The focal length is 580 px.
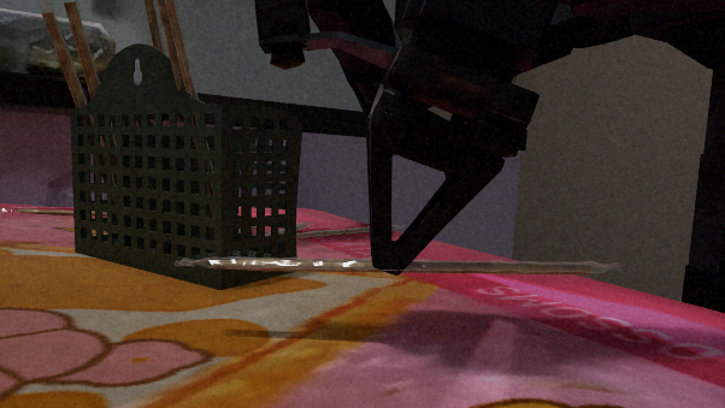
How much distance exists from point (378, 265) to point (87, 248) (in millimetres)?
301

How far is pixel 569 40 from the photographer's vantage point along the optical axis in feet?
2.839

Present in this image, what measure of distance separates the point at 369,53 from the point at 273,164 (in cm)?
15.7

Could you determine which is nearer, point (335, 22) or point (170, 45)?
point (170, 45)

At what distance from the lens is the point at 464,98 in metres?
0.290

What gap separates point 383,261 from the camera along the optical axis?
0.296 m

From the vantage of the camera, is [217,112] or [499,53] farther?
[217,112]

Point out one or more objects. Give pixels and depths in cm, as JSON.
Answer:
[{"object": "dark green utensil basket", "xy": [166, 199], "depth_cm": 42.2}]

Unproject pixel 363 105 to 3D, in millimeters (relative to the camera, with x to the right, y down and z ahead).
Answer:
(1, -146, 865)

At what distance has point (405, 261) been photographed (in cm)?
29.6

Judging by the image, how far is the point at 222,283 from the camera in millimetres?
396

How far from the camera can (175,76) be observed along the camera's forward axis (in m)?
0.403

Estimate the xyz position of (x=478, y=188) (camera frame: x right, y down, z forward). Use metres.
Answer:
(0.056, -0.008, 0.281)

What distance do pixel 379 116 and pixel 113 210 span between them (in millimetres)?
280

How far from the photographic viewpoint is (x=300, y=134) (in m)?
0.449

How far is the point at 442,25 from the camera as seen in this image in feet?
0.901

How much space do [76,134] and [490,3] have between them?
0.367 meters

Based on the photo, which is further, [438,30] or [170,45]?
[170,45]
